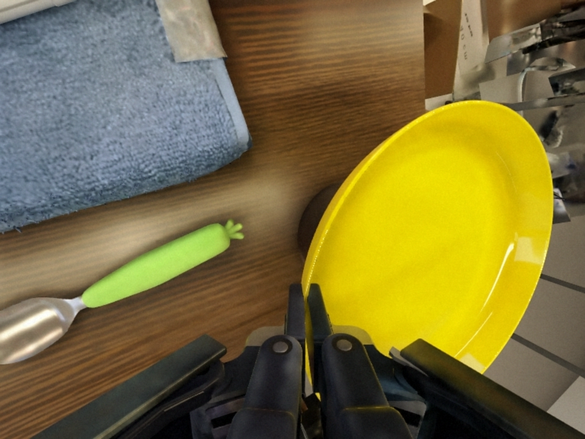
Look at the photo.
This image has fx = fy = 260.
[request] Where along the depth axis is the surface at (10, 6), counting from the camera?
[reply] roughly 10.0 cm
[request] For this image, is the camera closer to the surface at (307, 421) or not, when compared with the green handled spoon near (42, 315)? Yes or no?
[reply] no
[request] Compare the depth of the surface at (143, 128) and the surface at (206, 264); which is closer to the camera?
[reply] the surface at (143, 128)
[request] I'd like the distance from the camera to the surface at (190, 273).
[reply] roughly 18.5 cm
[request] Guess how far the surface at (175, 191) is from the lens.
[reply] roughly 16.9 cm
